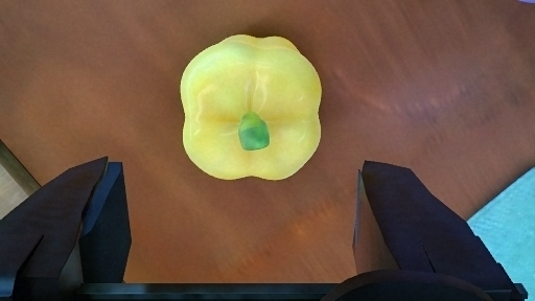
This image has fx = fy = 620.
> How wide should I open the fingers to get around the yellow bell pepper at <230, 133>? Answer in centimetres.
4.3cm.
